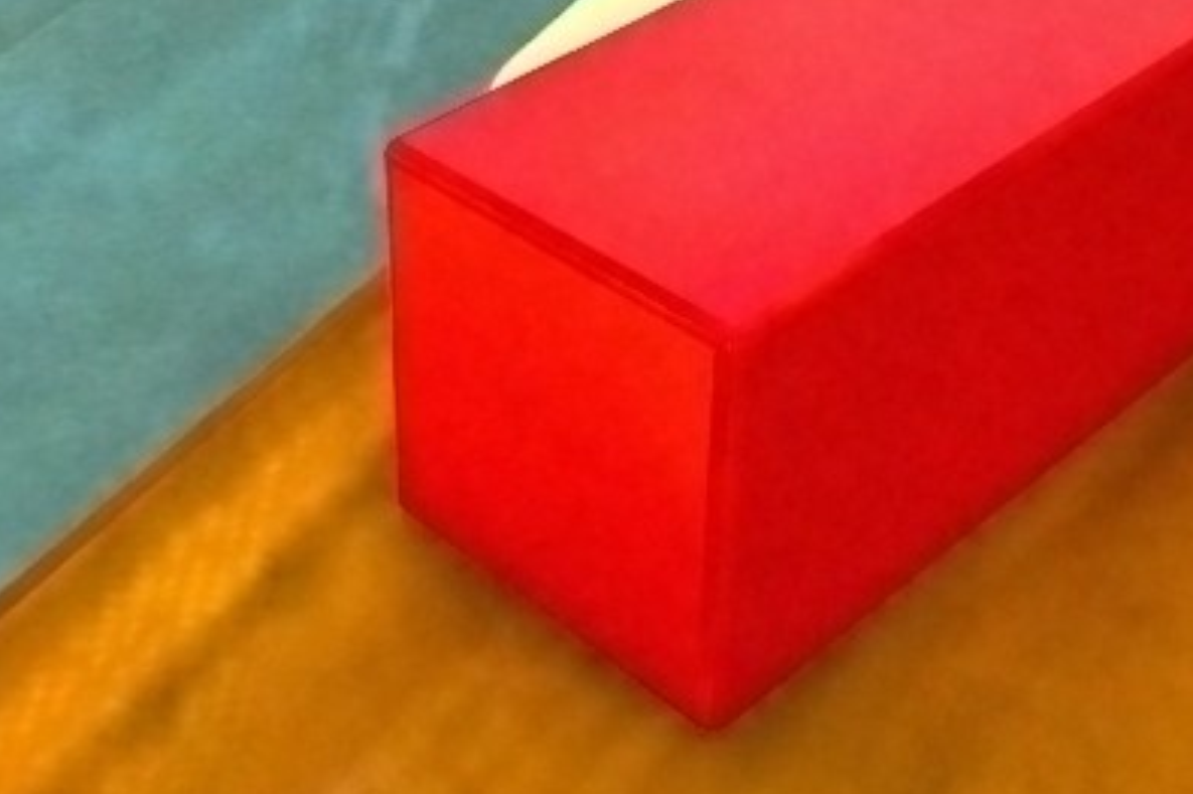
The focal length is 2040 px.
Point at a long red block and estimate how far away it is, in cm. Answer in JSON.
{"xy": [937, 188], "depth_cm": 11.6}
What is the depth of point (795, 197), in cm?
11.6
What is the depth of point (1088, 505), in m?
0.137
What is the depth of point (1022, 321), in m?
0.127
